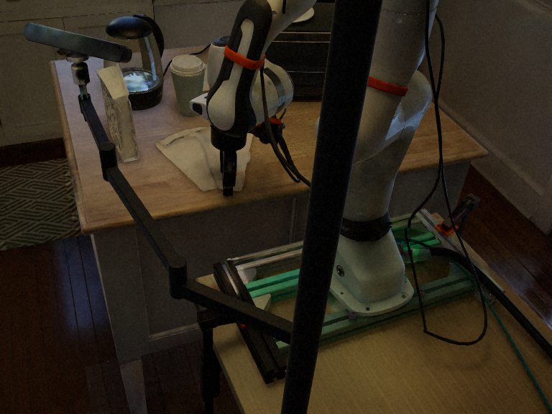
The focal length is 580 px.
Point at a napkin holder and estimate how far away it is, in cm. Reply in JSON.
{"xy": [121, 101], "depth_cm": 128.9}
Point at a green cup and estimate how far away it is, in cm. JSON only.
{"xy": [187, 93], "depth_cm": 149.6}
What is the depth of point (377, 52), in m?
0.844
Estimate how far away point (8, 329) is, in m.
2.077
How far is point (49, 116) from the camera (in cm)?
280.5
